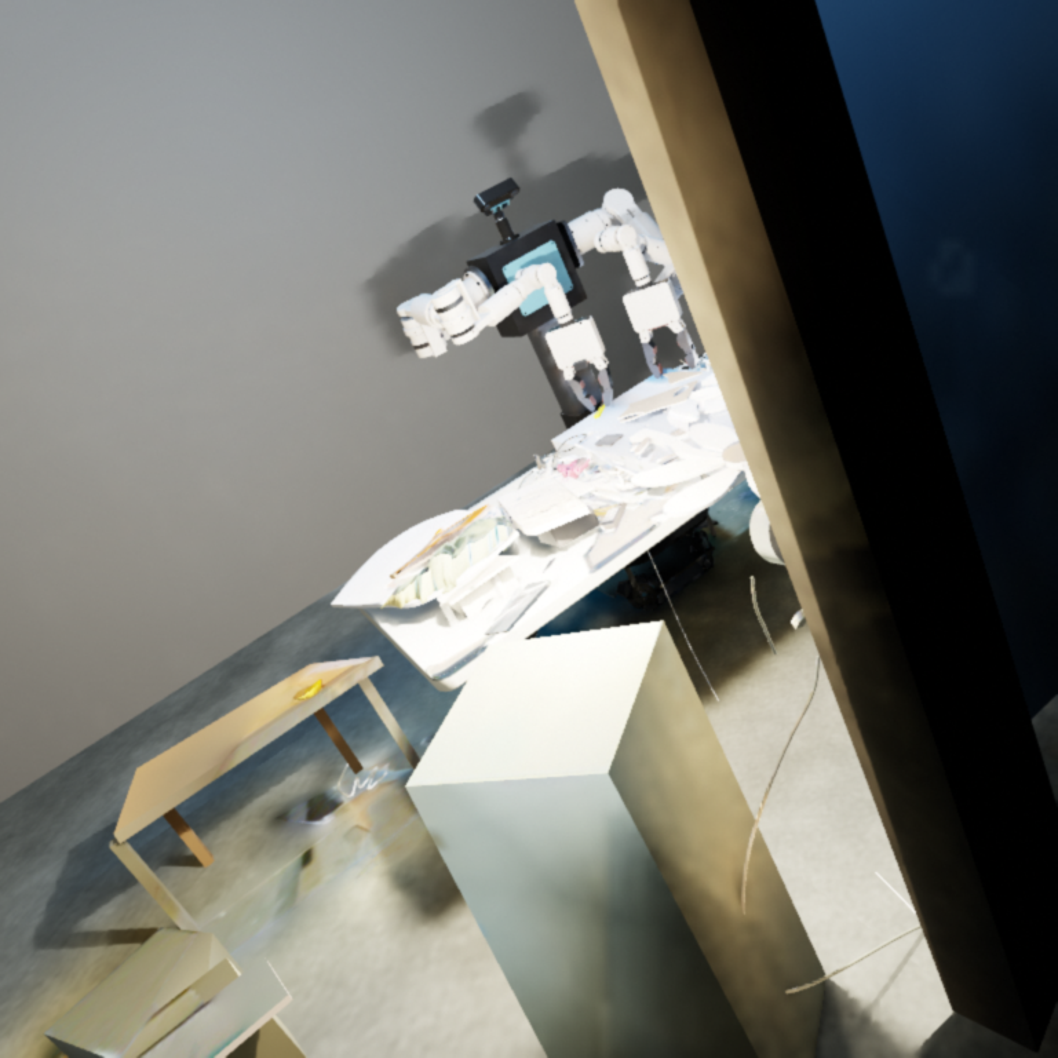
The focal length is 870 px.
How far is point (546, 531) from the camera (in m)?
2.072
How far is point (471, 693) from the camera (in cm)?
153.7
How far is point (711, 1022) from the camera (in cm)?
143.2
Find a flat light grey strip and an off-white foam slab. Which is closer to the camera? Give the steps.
Flat light grey strip: pixel (511, 615), depth: about 198.0 cm
Off-white foam slab: pixel (540, 500), depth: about 229.1 cm
Compare the depths: 198.0 < 229.1
Closer to the camera: flat light grey strip
